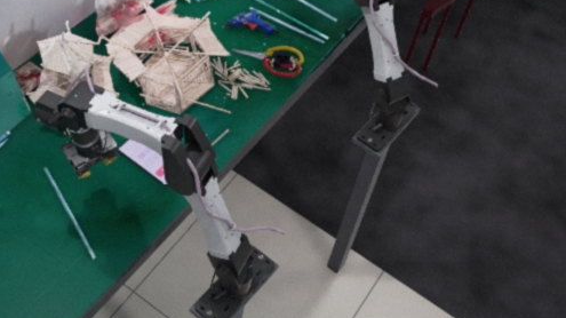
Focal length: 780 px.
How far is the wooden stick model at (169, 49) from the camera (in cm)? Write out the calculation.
Actual size ≈ 26.7 cm
Edges: (142, 16), (206, 92)
Apparent size = √((206 − 142)² + (92 − 16)²) = 99 px
Depth = focal length × actual size ÷ apparent size = 780 × 26.7 ÷ 99 = 210.4 cm
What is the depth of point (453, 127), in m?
3.01
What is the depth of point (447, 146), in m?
2.94
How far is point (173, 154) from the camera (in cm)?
139.0
